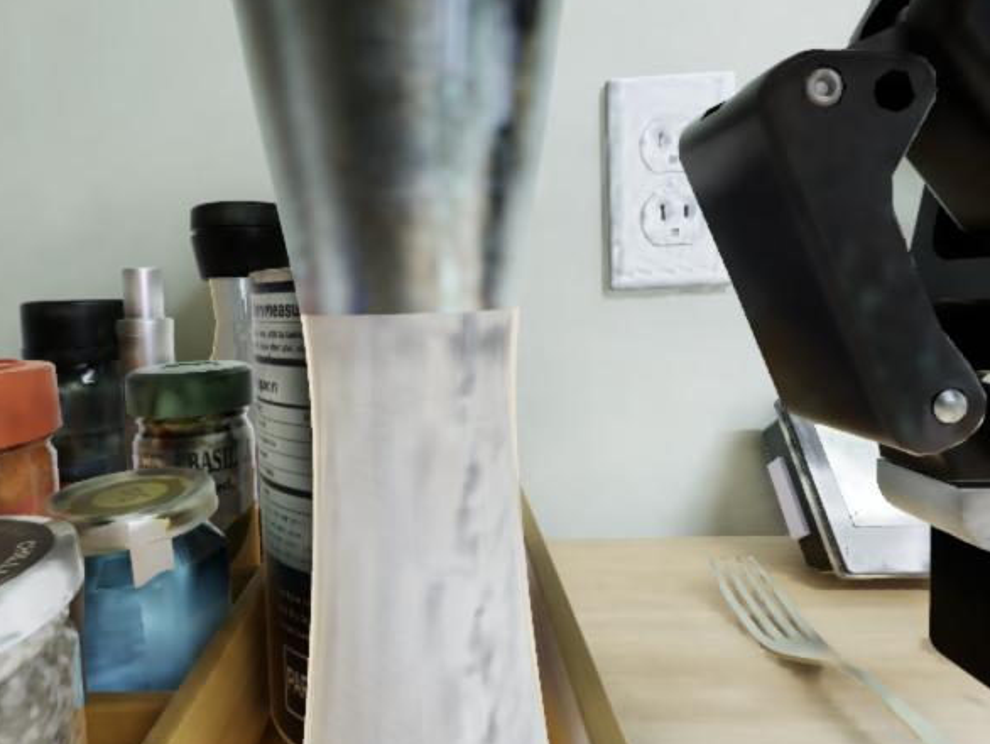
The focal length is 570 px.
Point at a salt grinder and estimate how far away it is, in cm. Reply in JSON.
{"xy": [409, 704], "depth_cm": 10.0}
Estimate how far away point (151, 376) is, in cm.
20.6
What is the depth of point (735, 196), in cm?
9.2
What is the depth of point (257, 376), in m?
0.171
